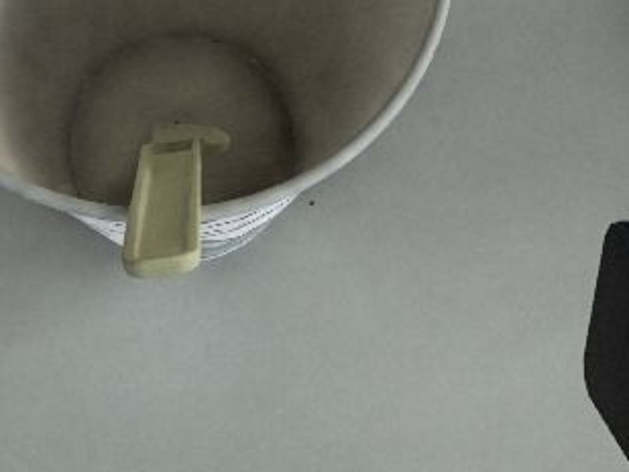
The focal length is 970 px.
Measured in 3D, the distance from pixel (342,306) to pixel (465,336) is 0.031 meters.
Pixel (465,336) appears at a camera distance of 0.250 meters.
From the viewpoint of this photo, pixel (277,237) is 0.250 meters away.
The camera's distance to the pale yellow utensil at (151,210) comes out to 0.125 meters.
